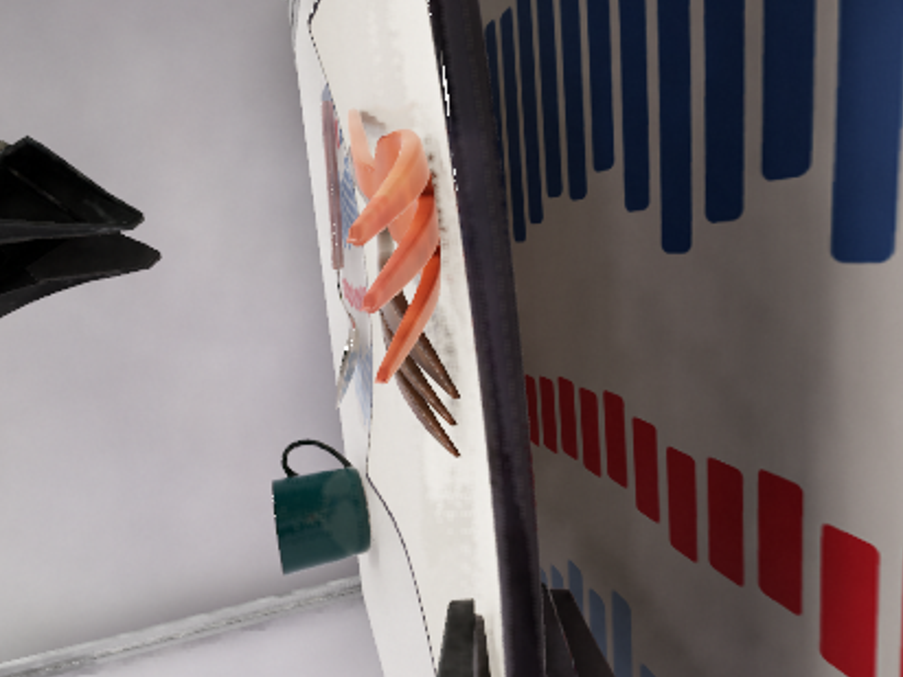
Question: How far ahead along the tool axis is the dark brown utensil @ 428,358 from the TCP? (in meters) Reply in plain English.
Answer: The dark brown utensil @ 428,358 lies ahead of the gripper tips, along the gripper axis, by 0.02 meters.

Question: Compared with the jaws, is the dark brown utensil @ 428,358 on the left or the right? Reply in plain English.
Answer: The side of the gripper that the dark brown utensil @ 428,358 is on is the left.

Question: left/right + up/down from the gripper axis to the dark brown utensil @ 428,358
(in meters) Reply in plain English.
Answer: The sideways and vertical offset from the gripper's axis to the dark brown utensil @ 428,358 is 0.01 meters left and 0.04 meters up.

